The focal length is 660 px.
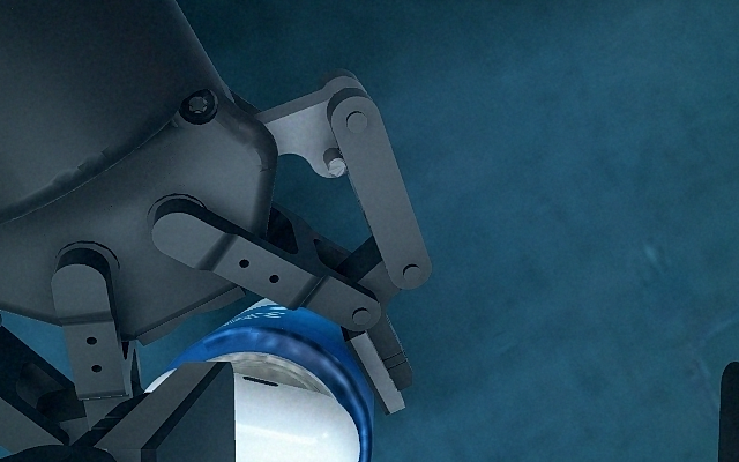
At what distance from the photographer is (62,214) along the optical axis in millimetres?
155

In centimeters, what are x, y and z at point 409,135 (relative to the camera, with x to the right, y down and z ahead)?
(1.7, -4.0, 27.8)

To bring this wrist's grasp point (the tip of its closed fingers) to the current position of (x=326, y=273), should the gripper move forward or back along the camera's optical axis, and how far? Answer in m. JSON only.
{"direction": "forward", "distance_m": 0.071}

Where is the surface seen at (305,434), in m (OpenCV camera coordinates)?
(-0.014, 0.045, 0.146)

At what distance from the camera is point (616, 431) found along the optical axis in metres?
0.283

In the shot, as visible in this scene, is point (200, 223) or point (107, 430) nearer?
point (107, 430)

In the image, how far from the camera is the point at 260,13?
0.277 metres

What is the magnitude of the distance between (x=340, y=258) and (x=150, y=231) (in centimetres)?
5.9

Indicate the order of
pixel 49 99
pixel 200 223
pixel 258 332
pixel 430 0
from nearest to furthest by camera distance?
pixel 49 99 → pixel 200 223 → pixel 258 332 → pixel 430 0

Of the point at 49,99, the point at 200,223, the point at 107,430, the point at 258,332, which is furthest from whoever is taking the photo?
the point at 258,332

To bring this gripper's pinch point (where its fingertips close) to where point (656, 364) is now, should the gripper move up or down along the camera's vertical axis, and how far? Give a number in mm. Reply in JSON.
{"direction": "down", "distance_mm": 27}

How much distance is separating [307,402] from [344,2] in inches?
7.23

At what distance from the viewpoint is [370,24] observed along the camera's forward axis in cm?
27.7

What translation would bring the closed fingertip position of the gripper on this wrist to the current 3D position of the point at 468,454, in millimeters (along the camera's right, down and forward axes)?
(25, 66, 177)

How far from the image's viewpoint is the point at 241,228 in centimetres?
16.6

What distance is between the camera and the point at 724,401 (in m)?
0.103

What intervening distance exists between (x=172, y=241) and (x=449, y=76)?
0.161 meters

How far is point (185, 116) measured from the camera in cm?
15.3

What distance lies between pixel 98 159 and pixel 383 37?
174 millimetres

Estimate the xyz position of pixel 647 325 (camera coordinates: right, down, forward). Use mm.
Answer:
(118, 40, 281)

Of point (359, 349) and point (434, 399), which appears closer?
point (359, 349)

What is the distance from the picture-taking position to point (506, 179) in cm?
27.9

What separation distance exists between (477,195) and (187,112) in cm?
15.5

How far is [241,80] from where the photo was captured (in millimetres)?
278

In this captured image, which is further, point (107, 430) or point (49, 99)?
point (49, 99)

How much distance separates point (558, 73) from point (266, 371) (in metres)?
0.182

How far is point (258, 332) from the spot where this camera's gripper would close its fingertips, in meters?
0.083
